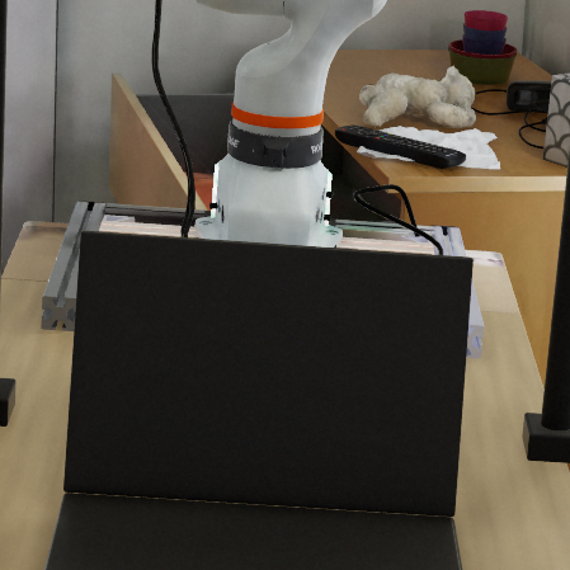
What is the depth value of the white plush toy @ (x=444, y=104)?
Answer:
3.26m.
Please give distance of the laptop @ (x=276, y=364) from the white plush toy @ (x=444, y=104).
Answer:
1.40m.
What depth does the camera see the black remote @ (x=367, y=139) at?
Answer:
3.11m.
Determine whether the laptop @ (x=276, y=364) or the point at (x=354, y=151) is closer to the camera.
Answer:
The laptop @ (x=276, y=364).
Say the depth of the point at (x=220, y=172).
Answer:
2.64m.
